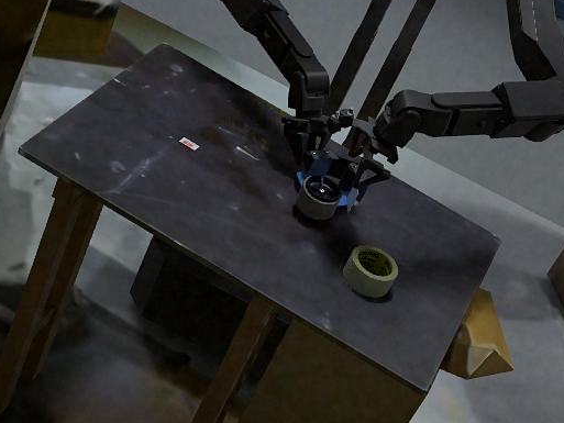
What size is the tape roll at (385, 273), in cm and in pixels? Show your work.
True span ≈ 9.9 cm
Opposite edges: (348, 258), (392, 283)
Span in pixels = √((392 − 348)² + (283 − 258)²) = 51 px
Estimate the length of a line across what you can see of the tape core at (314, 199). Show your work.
True span ≈ 8.2 cm
Opposite edges: (299, 192), (335, 209)
Span in pixels = √((335 − 299)² + (209 − 192)²) = 40 px
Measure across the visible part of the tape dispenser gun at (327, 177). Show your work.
True span ≈ 14.2 cm
Opposite edges: (304, 166), (364, 194)
Span in pixels = √((364 − 304)² + (194 − 166)²) = 66 px
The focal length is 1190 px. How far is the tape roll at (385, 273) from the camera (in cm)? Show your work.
Distance from the camera = focal length × true span / span in pixels = 1190 × 9.9 / 51 = 231.0 cm
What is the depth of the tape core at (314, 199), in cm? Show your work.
Distance from the camera = focal length × true span / span in pixels = 1190 × 8.2 / 40 = 243.9 cm
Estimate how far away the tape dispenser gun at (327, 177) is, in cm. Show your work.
Distance from the camera = focal length × true span / span in pixels = 1190 × 14.2 / 66 = 256.0 cm
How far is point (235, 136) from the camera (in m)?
2.62
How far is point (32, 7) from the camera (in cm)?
299.9
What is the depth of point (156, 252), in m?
3.05
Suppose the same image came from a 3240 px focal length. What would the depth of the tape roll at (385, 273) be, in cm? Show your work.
Distance from the camera = focal length × true span / span in pixels = 3240 × 9.9 / 51 = 628.9 cm
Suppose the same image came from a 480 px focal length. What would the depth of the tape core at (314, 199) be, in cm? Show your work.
Distance from the camera = focal length × true span / span in pixels = 480 × 8.2 / 40 = 98.4 cm
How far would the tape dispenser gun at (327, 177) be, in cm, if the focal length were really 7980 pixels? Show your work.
Distance from the camera = focal length × true span / span in pixels = 7980 × 14.2 / 66 = 1716.9 cm
